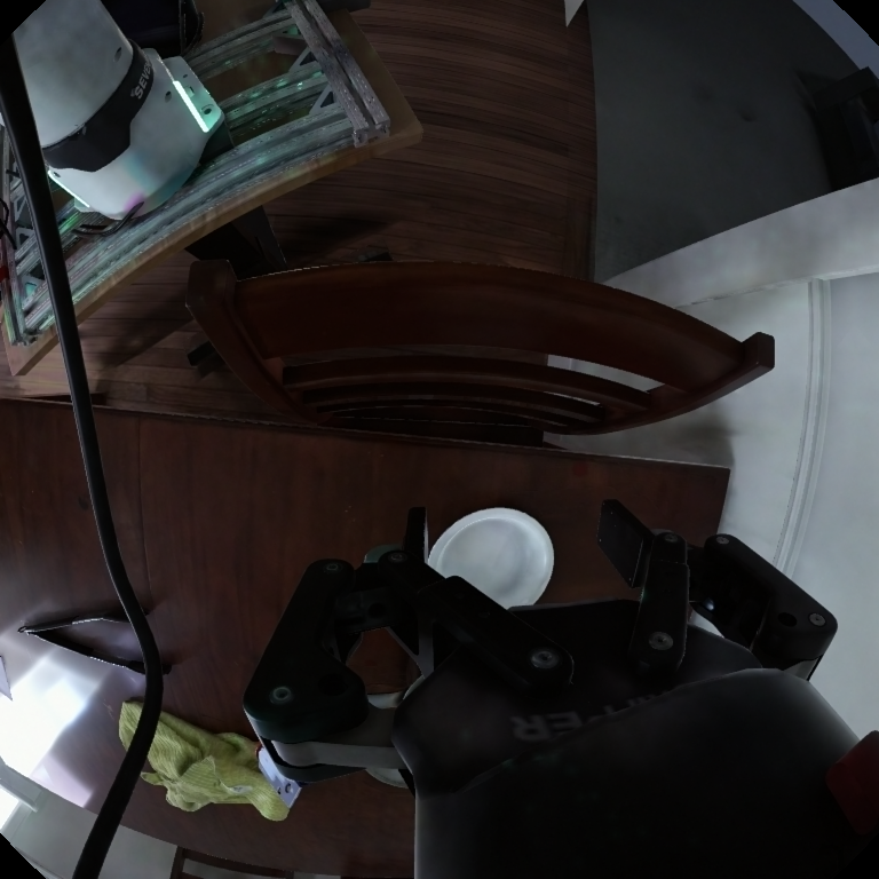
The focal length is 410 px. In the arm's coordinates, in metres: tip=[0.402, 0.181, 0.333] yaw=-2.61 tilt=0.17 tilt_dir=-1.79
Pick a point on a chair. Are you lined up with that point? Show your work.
Chair: at (305, 324)
Going straight down, the gripper lands at: (437, 441)
Gap right in the image ≈ -0.101 m
Gap up in the image ≈ 0.097 m
Image right, in the arm's axes = (cos(yaw), sin(yaw)) = (cos(-2.61), sin(-2.61)) = (-0.862, -0.507)
Image up, in the arm's axes = (-sin(yaw), cos(yaw)) = (0.507, -0.862)
Move = gap right · image right + gap up · image up = -0.101 · (-0.862, -0.507) + 0.097 · (0.507, -0.862) = (0.136, -0.032) m
Target = tip + move = (0.402, 0.181) + (0.136, -0.032) = (0.538, 0.149) m
Length of the move = √(0.136² + (-0.032)²) = 0.140 m
Lined up (within 0.02 m)? 0.140 ≥ 0.02, so no
